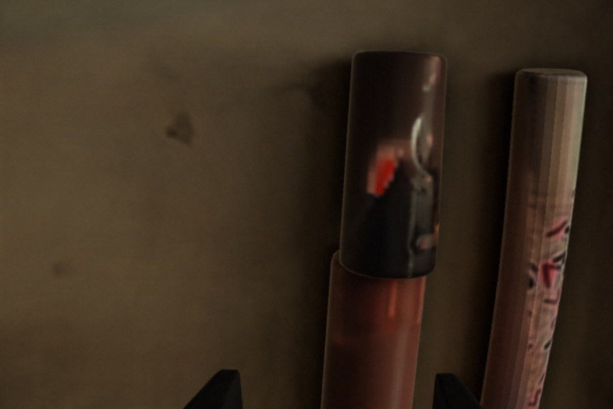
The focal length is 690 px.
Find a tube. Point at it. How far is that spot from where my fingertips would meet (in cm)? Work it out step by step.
Where the fingertips would meet: pixel (337, 401), depth ≈ 10.7 cm
Tube: pixel (532, 326), depth ≈ 14.6 cm
Ahead = object depth − fingertip depth = 14.6 − 10.7 = 3.9 cm
Right of the fingertips ≈ 4.1 cm
Down from the fingertips ≈ -0.4 cm
Distance = √(ahead² + right² + down²) = √(3.9² + 4.1² + (-0.4)²) = 5.7 cm
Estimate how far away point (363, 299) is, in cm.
13.6
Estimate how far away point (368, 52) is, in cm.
12.7
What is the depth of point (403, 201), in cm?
12.7
